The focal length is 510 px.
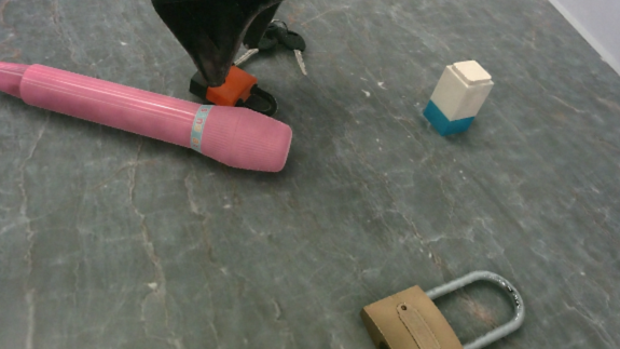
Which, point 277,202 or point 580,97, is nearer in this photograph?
point 277,202

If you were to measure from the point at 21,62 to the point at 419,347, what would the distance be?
0.38 meters

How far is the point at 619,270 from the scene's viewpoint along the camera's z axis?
1.332 feet

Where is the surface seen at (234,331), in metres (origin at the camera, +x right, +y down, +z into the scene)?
(-0.045, 0.094, 0.306)

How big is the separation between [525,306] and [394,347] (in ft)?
0.40

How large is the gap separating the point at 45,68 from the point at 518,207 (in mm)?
392

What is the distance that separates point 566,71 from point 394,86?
0.797ft

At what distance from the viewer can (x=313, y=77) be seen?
493 millimetres

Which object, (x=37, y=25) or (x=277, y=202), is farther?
(x=37, y=25)

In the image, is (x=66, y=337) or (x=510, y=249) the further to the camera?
(x=510, y=249)

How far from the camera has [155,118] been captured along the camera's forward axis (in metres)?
0.37

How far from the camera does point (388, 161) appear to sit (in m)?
0.43

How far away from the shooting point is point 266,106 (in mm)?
450

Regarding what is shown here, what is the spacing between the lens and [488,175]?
1.476 feet

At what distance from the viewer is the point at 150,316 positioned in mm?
301

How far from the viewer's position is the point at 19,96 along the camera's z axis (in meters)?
0.38

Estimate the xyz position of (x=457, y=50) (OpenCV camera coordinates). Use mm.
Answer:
(171, -144, 586)
